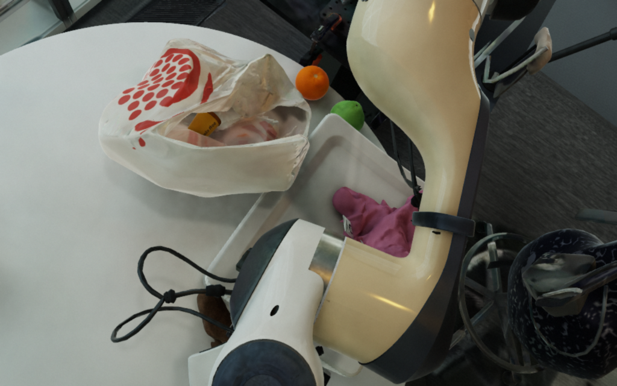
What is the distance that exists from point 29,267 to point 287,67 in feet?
2.071

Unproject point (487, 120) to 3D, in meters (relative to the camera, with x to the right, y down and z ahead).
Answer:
(0.147, -0.059, 0.304)

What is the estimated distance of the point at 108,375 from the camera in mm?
603

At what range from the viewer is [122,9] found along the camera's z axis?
1652mm

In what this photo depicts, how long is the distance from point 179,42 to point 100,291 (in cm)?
45.2

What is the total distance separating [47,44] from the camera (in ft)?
2.400

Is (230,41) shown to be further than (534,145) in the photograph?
No

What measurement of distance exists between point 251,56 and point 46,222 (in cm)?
52.3

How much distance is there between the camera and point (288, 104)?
73.2 centimetres

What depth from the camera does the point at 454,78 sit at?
0.958ft

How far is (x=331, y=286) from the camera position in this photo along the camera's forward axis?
0.291 meters

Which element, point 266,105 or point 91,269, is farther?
point 266,105

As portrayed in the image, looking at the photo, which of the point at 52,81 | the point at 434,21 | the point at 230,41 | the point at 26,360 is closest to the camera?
the point at 434,21

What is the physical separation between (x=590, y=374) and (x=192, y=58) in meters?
0.857

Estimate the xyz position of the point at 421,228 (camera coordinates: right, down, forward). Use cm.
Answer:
(9.8, 3.0, 32.1)

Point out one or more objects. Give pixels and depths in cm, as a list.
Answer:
- tall chair [497,294]: 149.0 cm
- white bag [241,151]: 43.6 cm
- orange fruit [308,84]: 79.0 cm
- yellow can [206,123]: 70.4 cm

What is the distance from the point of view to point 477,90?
11.93 inches

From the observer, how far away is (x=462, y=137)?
298 millimetres
